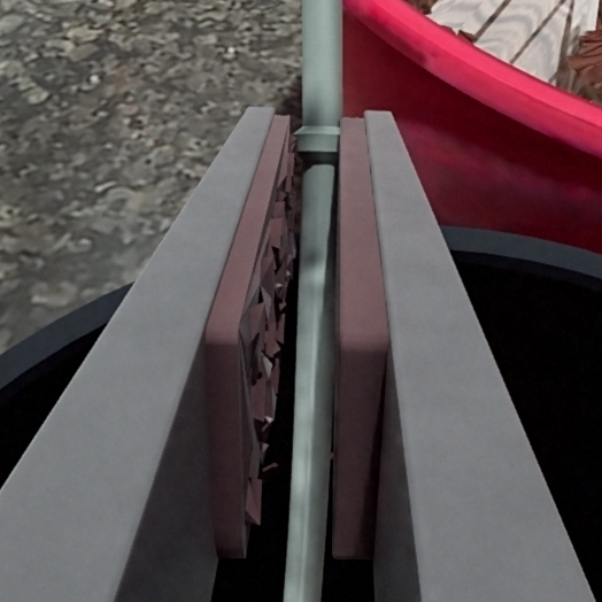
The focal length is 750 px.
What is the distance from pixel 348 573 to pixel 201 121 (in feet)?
0.75

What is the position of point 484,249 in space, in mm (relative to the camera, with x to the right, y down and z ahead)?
(33, -9, 133)

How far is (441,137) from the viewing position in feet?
0.69

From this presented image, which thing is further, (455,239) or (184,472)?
(455,239)

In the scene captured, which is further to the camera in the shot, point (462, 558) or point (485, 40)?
point (485, 40)

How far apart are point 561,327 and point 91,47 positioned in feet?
1.09

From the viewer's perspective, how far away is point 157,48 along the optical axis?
397 mm

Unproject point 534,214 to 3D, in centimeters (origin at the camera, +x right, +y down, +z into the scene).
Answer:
(6.7, -2.5, 20.8)

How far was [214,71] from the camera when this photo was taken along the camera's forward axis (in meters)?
0.39

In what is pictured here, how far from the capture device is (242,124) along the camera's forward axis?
0.09 meters

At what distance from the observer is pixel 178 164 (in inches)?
14.06

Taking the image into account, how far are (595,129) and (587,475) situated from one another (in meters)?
0.08

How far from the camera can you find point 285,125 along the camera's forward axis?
0.290ft

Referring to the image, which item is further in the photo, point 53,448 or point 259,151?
point 259,151

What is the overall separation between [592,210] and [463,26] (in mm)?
86

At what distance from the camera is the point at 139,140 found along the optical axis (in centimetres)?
36.5

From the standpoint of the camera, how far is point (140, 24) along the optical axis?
406 millimetres

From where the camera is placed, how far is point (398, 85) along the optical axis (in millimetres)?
209

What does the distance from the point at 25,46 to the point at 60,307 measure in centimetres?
16.4

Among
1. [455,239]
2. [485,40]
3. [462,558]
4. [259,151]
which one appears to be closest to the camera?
[462,558]

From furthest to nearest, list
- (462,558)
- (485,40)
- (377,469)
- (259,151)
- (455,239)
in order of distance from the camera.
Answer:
(485,40), (455,239), (259,151), (377,469), (462,558)

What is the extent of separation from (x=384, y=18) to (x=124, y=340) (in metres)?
0.15

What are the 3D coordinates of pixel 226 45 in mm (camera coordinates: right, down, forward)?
(-40, -137, 398)
